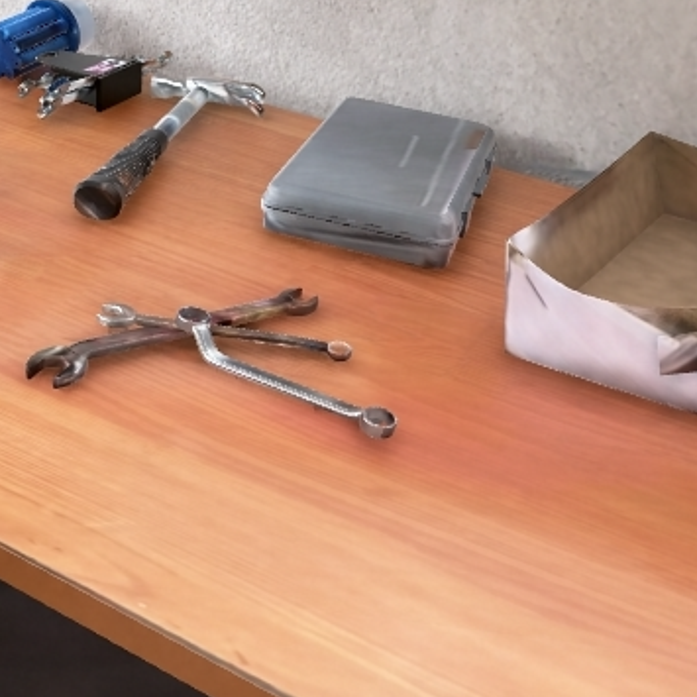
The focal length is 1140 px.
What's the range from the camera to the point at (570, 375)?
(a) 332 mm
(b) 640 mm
(b)
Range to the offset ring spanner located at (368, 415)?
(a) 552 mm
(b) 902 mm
(a)
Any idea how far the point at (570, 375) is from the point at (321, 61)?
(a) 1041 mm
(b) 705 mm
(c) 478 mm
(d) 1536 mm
(c)
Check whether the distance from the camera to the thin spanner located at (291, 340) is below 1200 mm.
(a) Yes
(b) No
(a)
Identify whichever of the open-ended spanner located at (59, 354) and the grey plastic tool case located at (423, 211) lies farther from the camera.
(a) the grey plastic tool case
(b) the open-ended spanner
(a)
